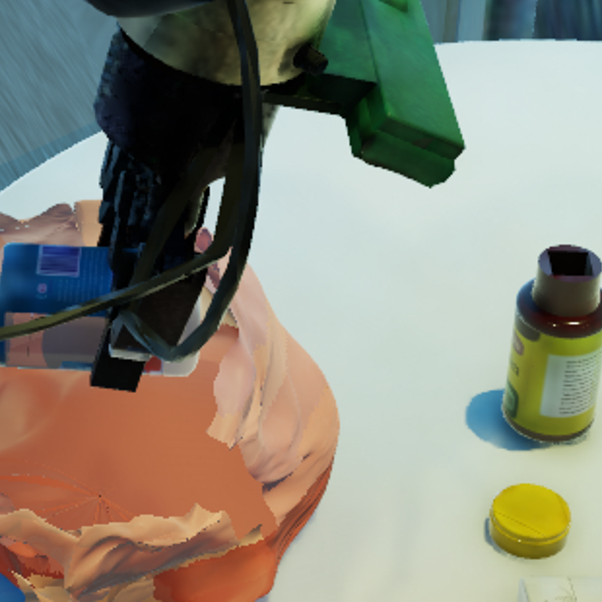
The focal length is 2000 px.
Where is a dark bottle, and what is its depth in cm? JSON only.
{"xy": [550, 311], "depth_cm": 103.8}
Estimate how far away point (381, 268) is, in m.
1.210
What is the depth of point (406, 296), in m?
1.188
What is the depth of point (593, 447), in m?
1.076
